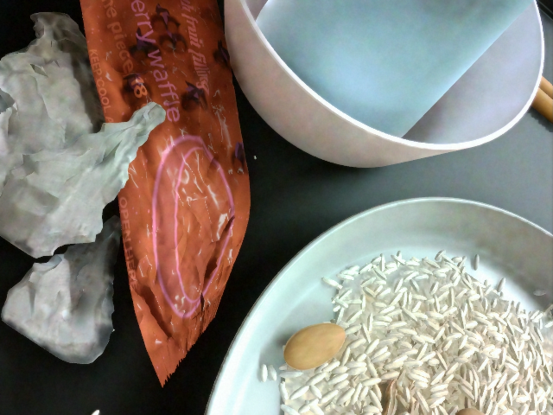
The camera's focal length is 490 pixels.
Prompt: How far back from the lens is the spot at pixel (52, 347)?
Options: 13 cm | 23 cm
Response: 13 cm

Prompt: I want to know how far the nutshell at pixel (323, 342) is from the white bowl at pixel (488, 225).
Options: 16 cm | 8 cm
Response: 8 cm

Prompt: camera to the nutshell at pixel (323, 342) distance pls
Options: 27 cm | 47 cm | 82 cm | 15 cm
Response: 15 cm

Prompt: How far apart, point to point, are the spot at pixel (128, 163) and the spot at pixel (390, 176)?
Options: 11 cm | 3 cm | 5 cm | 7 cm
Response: 11 cm

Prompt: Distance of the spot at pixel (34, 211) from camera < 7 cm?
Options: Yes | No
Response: No

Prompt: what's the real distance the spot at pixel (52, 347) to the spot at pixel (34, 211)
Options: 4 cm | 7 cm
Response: 4 cm

